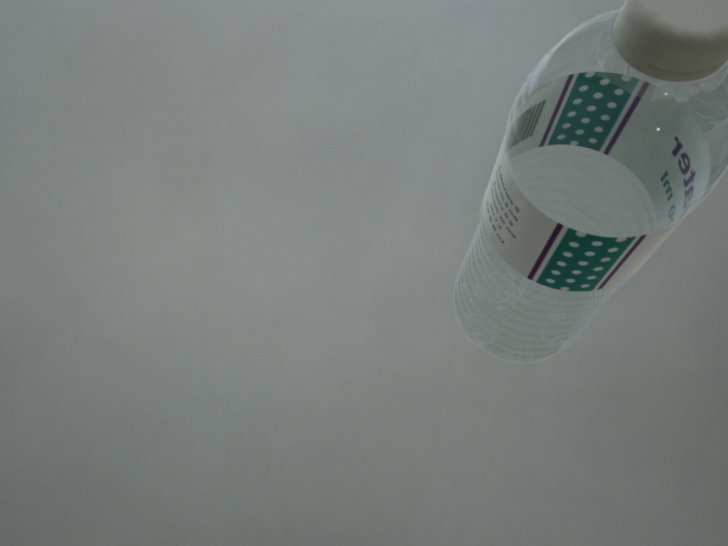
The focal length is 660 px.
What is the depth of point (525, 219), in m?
0.21
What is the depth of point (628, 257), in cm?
21.4
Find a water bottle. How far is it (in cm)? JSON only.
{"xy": [594, 203], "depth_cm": 18.7}
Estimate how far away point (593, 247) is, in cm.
20.7
